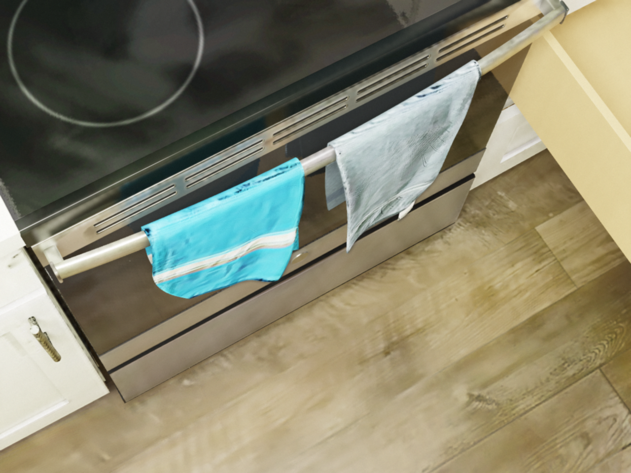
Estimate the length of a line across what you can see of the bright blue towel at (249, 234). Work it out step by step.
Actual size ~ 20.7 cm
Opposite edges: (153, 278), (302, 211)
Size in the image = sqrt((302 - 153)**2 + (278 - 211)**2) = 163 px
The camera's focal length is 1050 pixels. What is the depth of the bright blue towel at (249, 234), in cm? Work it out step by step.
Depth = focal length * actual size / size in the image = 1050 * 20.7 / 163 = 133.3 cm
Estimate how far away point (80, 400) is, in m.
1.83
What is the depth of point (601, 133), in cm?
154.3
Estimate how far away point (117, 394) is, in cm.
199.8
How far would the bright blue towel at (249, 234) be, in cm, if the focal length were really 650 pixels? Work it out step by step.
Depth = focal length * actual size / size in the image = 650 * 20.7 / 163 = 82.5 cm
